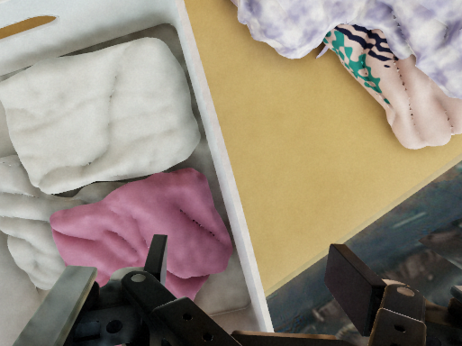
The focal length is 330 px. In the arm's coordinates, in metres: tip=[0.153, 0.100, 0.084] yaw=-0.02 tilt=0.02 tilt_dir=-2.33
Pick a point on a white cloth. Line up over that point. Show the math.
White cloth: pixel (131, 109)
Where the gripper would land: (227, 192)
Offset right in the picture ≈ -0.088 m
Offset up in the picture ≈ 0.059 m
Picture right, in the arm's axes = (cos(yaw), sin(yaw)) = (cos(-0.02), sin(-0.02)) = (1.000, -0.020)
Picture up, in the arm's axes = (-sin(yaw), cos(yaw)) = (0.020, 1.000)
Move = offset right × picture right + offset up × picture up = -0.088 × (1.000, -0.020) + 0.059 × (0.020, 1.000) = (-0.087, 0.061) m
Target = tip + move = (0.153, 0.100) + (-0.087, 0.061) = (0.066, 0.161) m
Length of the move = √((-0.087)² + 0.061²) = 0.106 m
Lined up before the move (within 0.02 m)? 0.106 ≥ 0.02, so no
